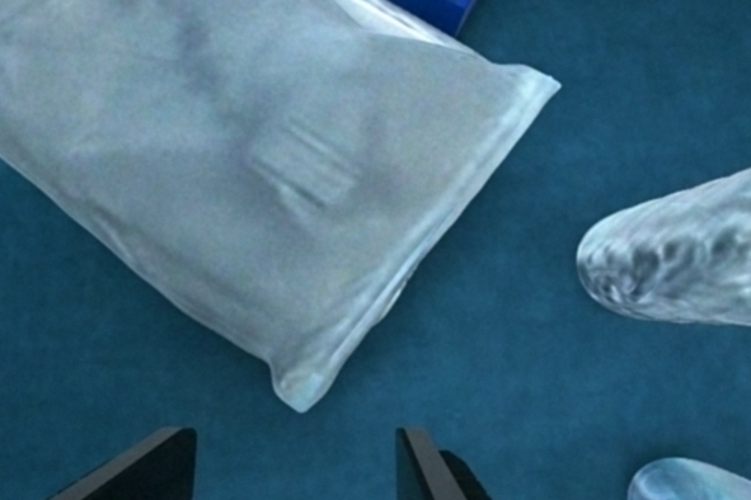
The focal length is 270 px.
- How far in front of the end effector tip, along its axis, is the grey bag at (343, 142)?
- About 3.9 cm
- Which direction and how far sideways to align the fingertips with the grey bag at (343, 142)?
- 1.0 cm right
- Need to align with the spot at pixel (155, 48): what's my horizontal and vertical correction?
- 7.5 cm left; 15.6 cm up
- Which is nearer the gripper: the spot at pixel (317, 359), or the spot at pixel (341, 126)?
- The spot at pixel (317, 359)
